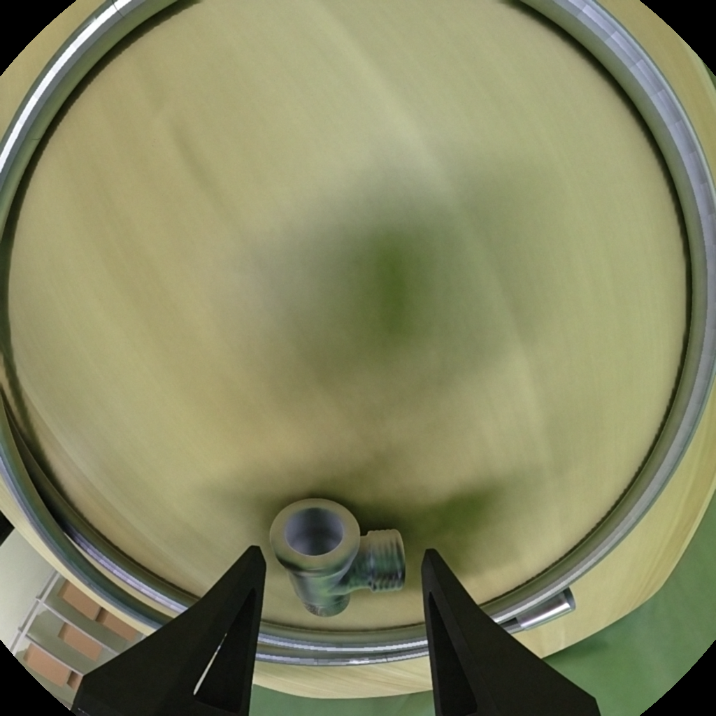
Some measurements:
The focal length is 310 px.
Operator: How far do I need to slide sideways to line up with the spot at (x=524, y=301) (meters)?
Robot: 0.05 m to the right
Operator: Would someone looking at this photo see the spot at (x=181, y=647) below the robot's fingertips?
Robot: yes
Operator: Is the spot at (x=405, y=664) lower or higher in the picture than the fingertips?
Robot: lower
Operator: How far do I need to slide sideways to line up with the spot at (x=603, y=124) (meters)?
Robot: 0.07 m to the right
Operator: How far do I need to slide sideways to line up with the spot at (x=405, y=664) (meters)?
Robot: 0.05 m to the right
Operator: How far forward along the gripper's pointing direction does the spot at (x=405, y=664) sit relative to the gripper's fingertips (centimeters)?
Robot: 1 cm
